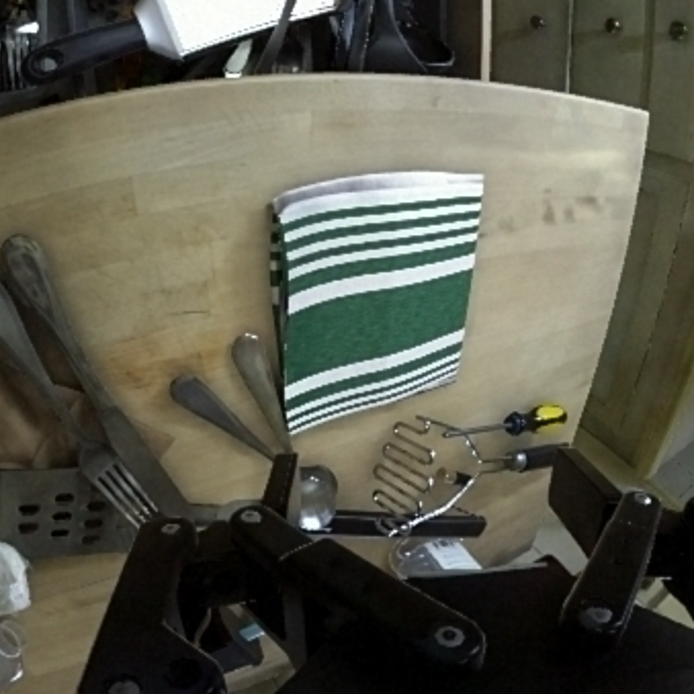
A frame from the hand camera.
Which is further into the scene, the spot at x=598, y=604 or the green striped towel located at x=336, y=324? green striped towel located at x=336, y=324
Estimate the distance from the camera to the slotted metal spatula located at x=9, y=492. In centimeters, please. A rough figure will do. Leave out the unit. 26
Which is further off, the spot at x=600, y=361 or the spot at x=537, y=682? spot at x=600, y=361
hey which is further back, the spot at x=494, y=312 or the spot at x=129, y=283 spot at x=494, y=312
